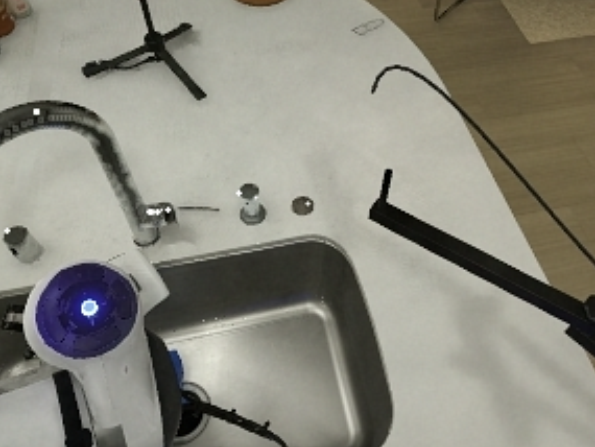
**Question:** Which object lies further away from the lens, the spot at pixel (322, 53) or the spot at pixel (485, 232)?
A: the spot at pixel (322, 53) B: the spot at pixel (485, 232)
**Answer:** A

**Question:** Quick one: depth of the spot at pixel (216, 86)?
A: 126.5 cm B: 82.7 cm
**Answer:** A

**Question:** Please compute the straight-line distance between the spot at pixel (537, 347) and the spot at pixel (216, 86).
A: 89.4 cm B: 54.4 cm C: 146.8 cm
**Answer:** A

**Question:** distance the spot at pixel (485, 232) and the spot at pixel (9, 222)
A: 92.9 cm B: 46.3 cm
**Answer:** A

